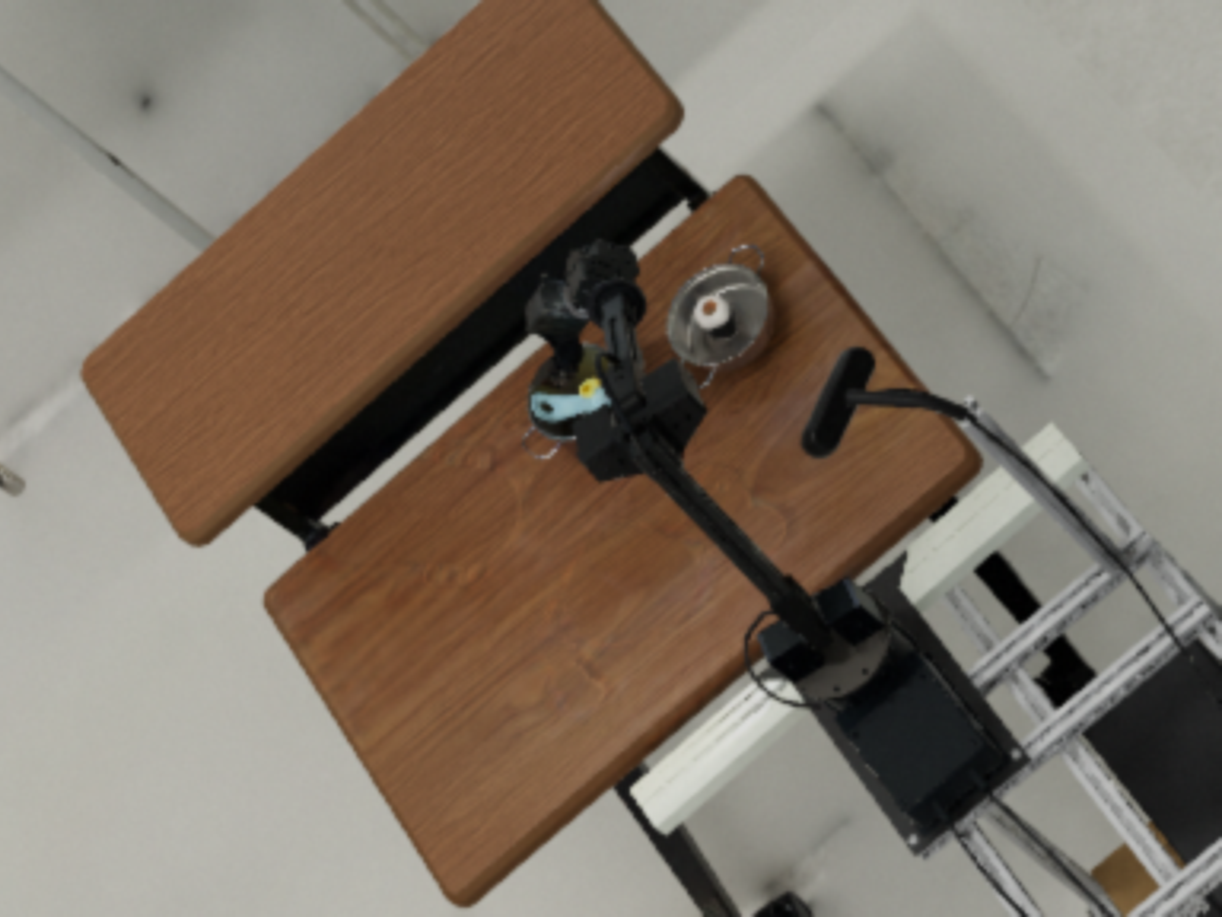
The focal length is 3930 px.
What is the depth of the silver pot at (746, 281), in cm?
357.6
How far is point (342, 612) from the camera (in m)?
3.661
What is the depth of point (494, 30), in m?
3.676
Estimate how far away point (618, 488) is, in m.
3.556
